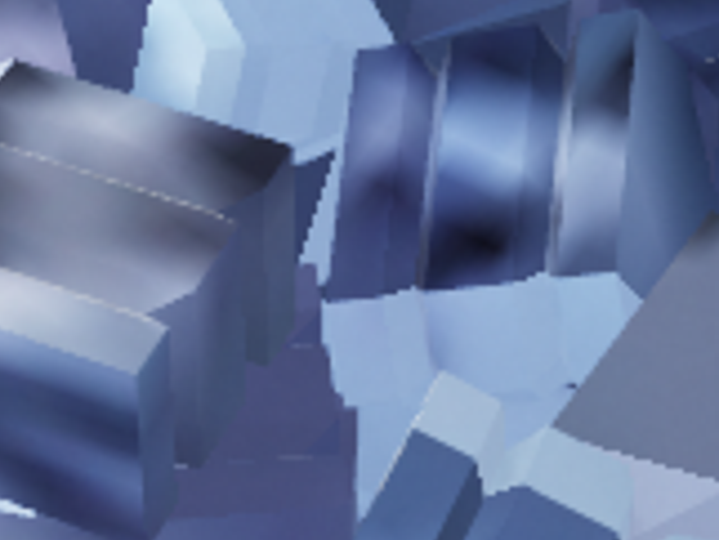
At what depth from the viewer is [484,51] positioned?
224 mm

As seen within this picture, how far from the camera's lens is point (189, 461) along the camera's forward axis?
0.20 meters

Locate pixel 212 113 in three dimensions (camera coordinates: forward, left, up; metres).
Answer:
(0.226, 0.009, 0.009)

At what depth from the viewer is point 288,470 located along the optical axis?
7.97 inches

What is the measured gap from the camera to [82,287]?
0.19 m

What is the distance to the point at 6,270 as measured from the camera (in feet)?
0.64

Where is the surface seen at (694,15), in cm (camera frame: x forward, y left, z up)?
(22.9, -2.0, 1.5)

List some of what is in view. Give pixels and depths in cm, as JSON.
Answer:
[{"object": "small ribbed component", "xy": [109, 359], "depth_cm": 18.9}]

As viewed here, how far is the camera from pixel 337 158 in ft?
0.80

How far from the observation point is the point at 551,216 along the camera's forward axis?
0.716ft

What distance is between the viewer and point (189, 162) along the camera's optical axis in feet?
0.65
